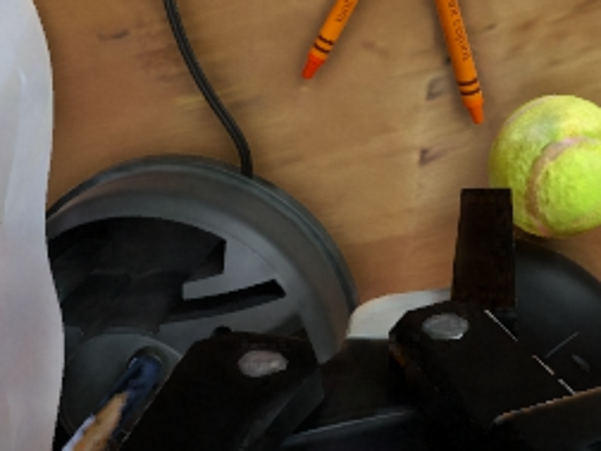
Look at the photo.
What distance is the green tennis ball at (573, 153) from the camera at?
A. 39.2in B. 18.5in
B. 18.5in
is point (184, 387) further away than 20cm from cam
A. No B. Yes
A. No
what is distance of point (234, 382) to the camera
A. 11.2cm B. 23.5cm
A. 11.2cm
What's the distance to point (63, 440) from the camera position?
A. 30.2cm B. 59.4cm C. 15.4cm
B. 59.4cm
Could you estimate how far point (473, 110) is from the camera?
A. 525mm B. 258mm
A. 525mm
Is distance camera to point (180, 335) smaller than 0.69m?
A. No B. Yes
B. Yes
